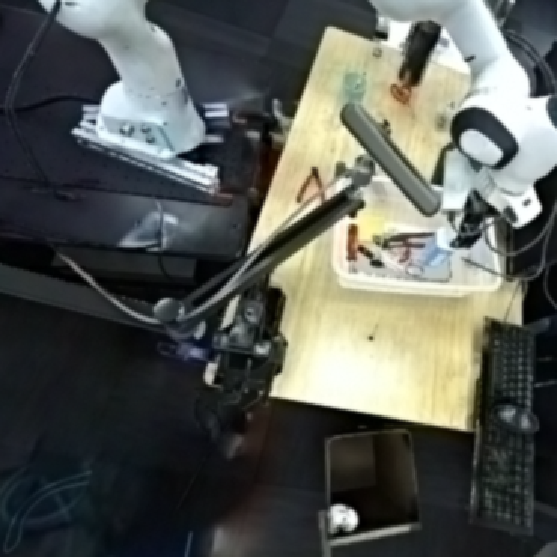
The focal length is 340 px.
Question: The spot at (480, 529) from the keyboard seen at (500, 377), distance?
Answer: 42.3 inches

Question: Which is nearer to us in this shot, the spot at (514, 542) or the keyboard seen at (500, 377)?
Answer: the keyboard seen at (500, 377)

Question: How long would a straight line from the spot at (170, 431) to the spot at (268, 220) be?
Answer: 40.0 inches

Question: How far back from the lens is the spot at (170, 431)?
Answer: 59.0 inches

